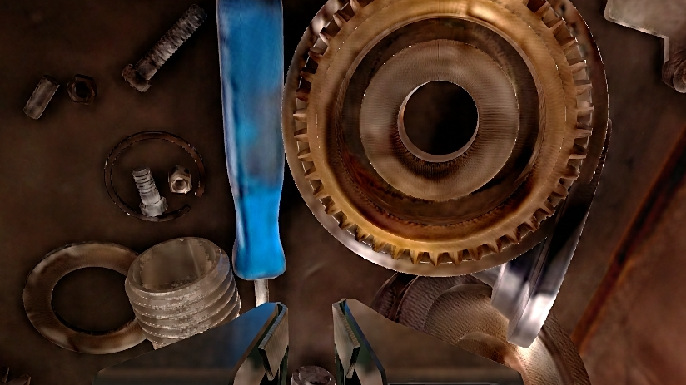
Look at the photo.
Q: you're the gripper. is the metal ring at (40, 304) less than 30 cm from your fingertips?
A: yes
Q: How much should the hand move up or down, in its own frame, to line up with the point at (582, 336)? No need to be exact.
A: 7 cm down
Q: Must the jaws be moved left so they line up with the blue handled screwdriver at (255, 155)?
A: yes
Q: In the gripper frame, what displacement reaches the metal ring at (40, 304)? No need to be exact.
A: 10 cm to the left; 3 cm down; 7 cm forward
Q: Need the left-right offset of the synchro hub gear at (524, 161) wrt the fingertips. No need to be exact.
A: 6 cm to the right
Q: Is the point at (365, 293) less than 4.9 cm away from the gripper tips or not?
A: no
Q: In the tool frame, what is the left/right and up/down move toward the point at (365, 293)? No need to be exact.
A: 2 cm to the right; 4 cm down
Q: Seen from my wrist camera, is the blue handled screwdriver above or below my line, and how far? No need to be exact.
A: 3 cm up
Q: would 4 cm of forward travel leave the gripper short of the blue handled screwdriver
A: yes
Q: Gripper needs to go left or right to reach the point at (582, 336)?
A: right
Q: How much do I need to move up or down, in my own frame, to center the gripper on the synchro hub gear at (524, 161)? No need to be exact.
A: 3 cm up
